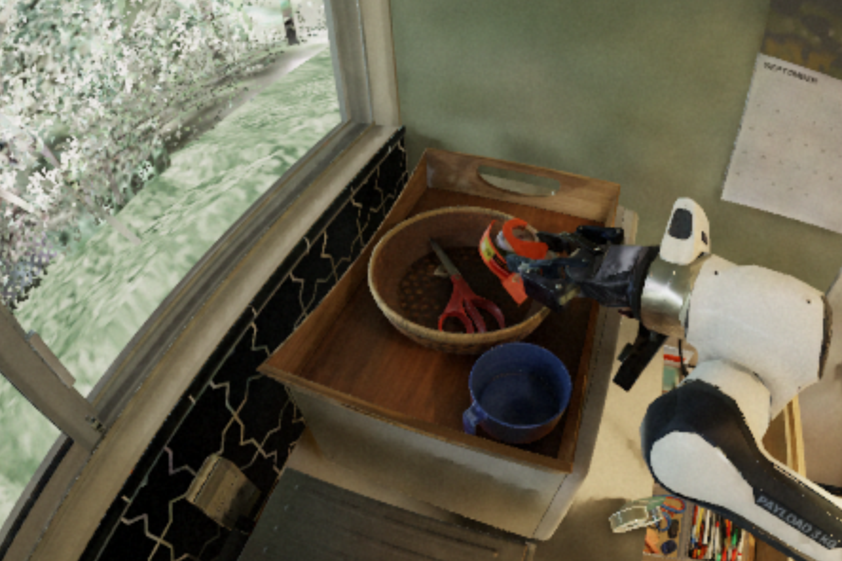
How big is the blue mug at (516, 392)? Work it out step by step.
Actual span ≈ 10.8 cm
Edges: (470, 384), (568, 401)
Span in pixels = √((568 − 470)² + (401 − 384)²) = 99 px
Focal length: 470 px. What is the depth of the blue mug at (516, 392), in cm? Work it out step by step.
Distance from the camera = focal length × actual span / span in pixels = 470 × 10.8 / 99 = 51.3 cm
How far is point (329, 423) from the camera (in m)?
0.633
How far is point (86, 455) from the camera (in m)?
0.434
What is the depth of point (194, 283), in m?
0.650
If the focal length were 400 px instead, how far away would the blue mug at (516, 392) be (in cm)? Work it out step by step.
Distance from the camera = focal length × actual span / span in pixels = 400 × 10.8 / 99 = 43.6 cm
